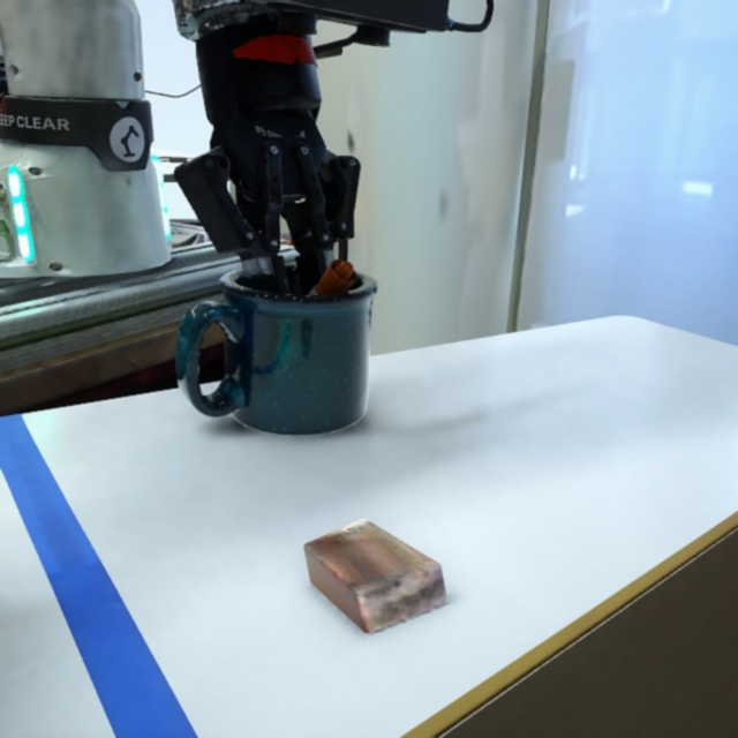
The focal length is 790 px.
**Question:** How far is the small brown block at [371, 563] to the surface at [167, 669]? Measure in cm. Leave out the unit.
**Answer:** 9.2

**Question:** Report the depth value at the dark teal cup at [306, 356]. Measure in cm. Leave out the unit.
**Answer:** 48.5

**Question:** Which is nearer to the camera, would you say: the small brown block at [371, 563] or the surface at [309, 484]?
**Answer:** small brown block at [371, 563]

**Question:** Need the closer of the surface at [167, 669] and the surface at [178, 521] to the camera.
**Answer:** surface at [167, 669]

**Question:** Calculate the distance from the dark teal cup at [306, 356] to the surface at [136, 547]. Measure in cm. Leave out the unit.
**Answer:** 16.0

